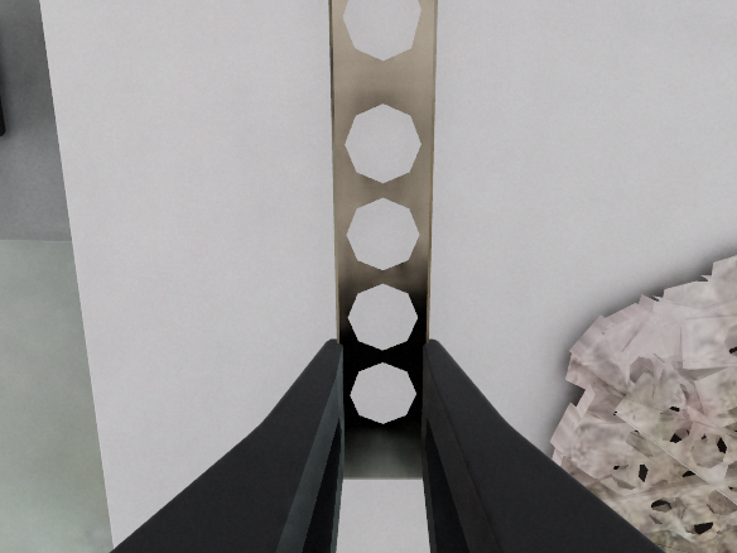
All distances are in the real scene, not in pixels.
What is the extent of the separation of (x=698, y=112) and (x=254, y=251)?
144 mm

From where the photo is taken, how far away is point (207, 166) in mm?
155

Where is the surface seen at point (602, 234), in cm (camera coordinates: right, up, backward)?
(7.6, 1.4, -15.9)

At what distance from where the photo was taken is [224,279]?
0.164 meters

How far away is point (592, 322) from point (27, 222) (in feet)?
2.762

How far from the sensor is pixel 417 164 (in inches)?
3.27

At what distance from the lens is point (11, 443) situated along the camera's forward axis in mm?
1063

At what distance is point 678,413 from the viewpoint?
162 mm

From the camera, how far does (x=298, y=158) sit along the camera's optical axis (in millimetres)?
154

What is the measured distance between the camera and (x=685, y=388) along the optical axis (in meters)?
0.164

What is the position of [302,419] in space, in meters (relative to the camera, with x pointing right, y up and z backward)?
(-0.008, -0.018, -0.063)

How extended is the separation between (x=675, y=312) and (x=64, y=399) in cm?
116.6

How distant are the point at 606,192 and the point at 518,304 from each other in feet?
0.147

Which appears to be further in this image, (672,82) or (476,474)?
(672,82)

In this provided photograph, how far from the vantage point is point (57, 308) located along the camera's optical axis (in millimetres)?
990

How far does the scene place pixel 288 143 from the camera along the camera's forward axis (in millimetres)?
153

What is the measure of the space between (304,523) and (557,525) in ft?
0.088

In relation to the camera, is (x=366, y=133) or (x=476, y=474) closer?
(x=476, y=474)

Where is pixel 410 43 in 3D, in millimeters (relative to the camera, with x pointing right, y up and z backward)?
(13, 68, -146)

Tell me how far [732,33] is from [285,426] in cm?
16.9
